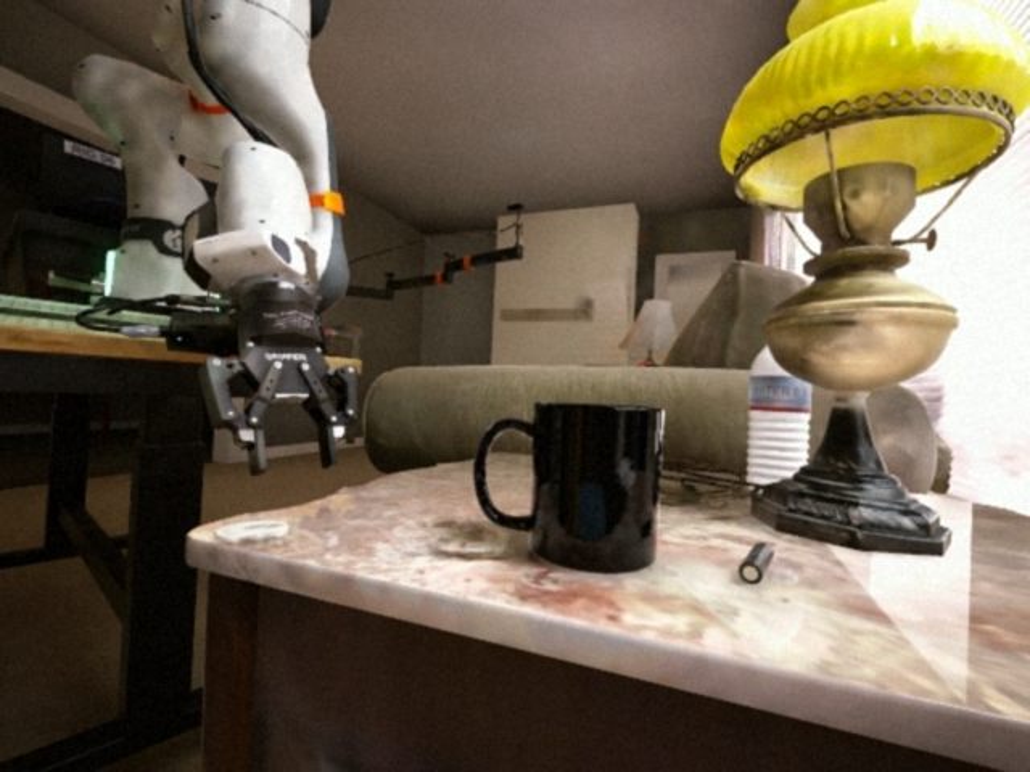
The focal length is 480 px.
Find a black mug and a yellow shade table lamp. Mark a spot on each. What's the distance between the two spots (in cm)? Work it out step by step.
Black mug: pixel (601, 481), depth ≈ 27.0 cm
Yellow shade table lamp: pixel (927, 100), depth ≈ 32.2 cm
Offset across the image ≈ 33.7 cm
Depth offset = 32.2 - 27.0 = 5.2 cm
Straight-line distance = √(offset across the image² + depth offset²) = √(33.7² + 5.2²) = 34.1 cm
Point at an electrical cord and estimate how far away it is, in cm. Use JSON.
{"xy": [689, 491], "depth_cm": 50.6}
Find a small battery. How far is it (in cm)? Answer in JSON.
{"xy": [760, 554], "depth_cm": 28.4}
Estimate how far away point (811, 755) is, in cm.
20.6
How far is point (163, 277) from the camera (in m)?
0.762
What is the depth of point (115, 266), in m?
0.749
